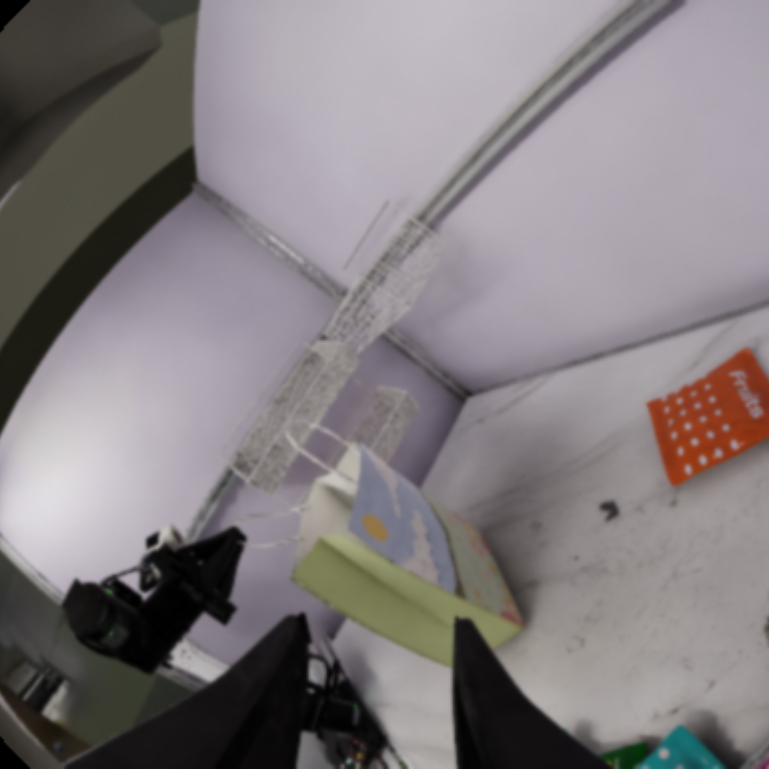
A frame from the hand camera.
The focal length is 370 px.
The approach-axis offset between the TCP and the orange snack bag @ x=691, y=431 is 0.230 m.
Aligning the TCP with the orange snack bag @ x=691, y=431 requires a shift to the right.
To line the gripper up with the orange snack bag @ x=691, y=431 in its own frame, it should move 0.313 m right and 0.050 m down.
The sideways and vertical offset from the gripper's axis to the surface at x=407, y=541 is 0.007 m right and 0.166 m down.
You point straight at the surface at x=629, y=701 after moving 0.211 m right and 0.251 m down.
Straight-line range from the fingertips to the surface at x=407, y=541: 0.289 m.
